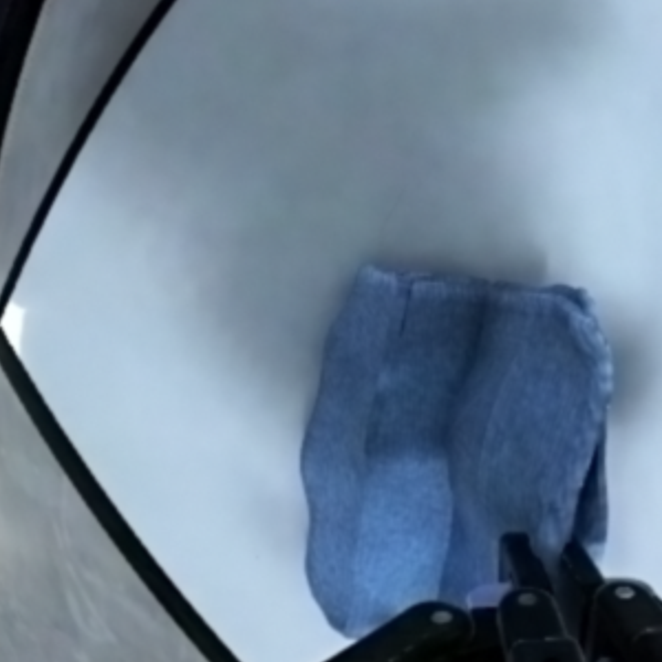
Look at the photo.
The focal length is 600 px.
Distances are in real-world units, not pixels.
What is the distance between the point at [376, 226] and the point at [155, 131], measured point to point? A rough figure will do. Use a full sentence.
A string stretched from the point at [376, 226] to the point at [155, 131] would measure 13 centimetres.

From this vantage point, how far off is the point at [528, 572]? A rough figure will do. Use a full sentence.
In this image, the depth of the point at [528, 572] is roughly 12 centimetres.

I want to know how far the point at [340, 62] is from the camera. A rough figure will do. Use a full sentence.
From where the picture was taken, the point at [340, 62] is about 23 centimetres away.

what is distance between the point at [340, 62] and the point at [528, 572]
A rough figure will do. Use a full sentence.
Taking depth into account, the point at [340, 62] and the point at [528, 572] are 20 centimetres apart.

